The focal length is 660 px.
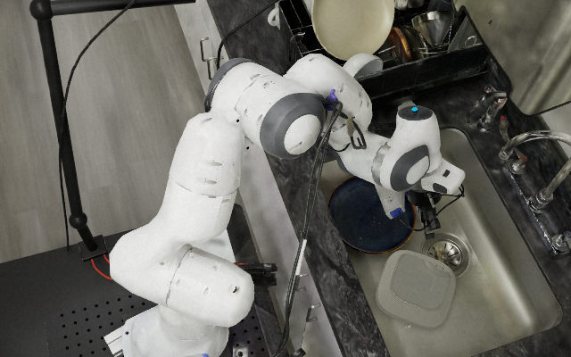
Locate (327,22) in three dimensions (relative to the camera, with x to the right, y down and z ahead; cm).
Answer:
(9.8, -36.0, 153.7)

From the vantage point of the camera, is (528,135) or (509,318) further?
(509,318)

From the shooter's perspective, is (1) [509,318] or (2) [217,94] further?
(1) [509,318]

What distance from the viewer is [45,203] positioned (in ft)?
8.042

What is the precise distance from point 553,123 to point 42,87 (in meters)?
2.014

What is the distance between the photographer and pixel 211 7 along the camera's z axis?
1.819 meters

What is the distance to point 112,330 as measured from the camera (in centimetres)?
146.9

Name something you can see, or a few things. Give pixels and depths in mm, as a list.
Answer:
- translucent plastic food tub (399, 294): 1516 mm

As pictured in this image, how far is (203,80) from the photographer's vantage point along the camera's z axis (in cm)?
250.7

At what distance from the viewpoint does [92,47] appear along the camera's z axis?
281.6cm

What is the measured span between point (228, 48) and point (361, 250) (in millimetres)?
625

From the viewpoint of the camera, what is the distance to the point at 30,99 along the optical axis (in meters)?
2.675

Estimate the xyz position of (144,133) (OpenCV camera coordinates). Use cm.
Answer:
(-55.3, -17.7, 261.6)

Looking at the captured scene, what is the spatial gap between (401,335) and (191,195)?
0.745m

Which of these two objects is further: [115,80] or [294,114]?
[115,80]

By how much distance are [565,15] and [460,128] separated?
59.0 cm

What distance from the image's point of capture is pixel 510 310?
1.561 meters

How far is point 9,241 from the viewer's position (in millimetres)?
2372
